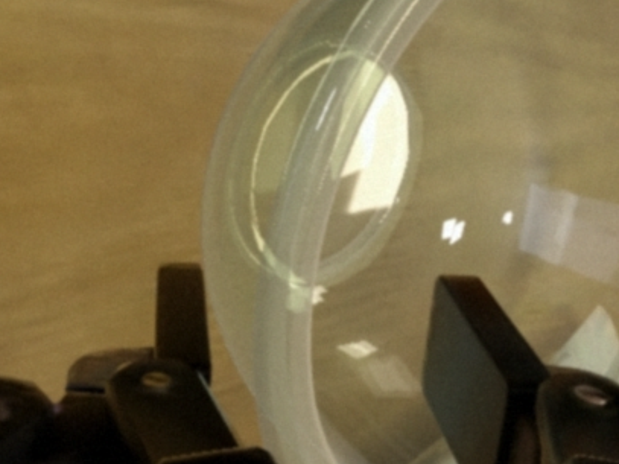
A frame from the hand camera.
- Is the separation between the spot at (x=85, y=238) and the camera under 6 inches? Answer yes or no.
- No
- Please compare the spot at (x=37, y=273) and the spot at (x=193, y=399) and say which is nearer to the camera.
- The spot at (x=193, y=399)
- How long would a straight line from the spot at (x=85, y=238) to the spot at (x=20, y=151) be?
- About 1.2 inches
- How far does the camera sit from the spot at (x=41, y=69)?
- About 9.1 inches
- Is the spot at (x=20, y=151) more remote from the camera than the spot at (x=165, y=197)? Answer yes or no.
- No
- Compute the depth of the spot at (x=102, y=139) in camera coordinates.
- About 9.8 inches
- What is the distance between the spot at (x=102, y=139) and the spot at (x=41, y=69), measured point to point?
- About 1.0 inches
